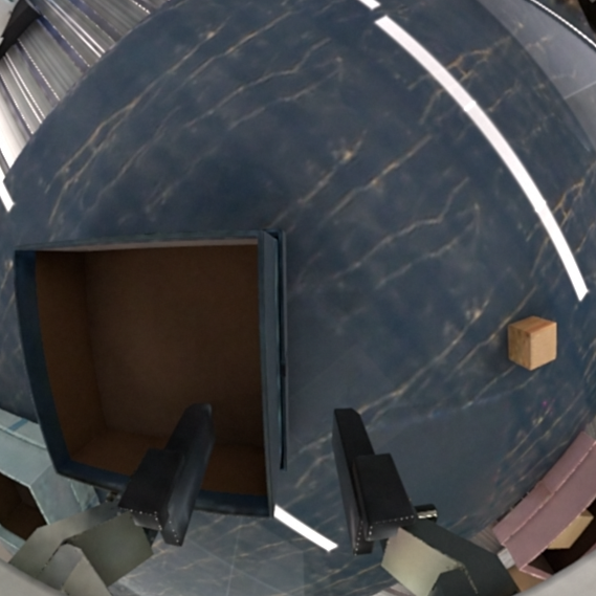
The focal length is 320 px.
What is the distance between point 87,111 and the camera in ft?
0.595

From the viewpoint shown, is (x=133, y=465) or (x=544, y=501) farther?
(x=544, y=501)

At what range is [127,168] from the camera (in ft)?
0.623

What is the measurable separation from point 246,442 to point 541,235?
279mm

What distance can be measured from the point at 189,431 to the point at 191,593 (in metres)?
0.381

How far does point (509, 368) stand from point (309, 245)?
19.2cm

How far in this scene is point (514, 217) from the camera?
19.8cm

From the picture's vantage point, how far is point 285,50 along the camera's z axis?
0.587 ft

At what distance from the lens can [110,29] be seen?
0.179m

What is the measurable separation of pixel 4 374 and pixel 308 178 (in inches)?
13.35

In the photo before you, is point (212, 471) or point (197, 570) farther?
point (197, 570)

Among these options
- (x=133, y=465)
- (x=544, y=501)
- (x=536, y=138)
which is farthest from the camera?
(x=544, y=501)

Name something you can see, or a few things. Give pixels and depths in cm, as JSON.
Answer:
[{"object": "light blue box", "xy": [4, 418], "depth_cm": 20.1}, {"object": "pink box", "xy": [549, 480], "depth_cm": 22.6}, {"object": "small wooden cube", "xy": [533, 346], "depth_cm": 18.2}]

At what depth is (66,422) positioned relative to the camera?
0.159 metres

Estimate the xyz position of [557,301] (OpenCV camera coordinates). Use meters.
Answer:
(0.225, 0.005, 0.208)

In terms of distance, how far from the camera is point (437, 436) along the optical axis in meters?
0.222

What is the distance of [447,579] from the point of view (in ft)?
0.115

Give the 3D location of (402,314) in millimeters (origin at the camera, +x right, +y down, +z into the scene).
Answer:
(72, 12, 207)
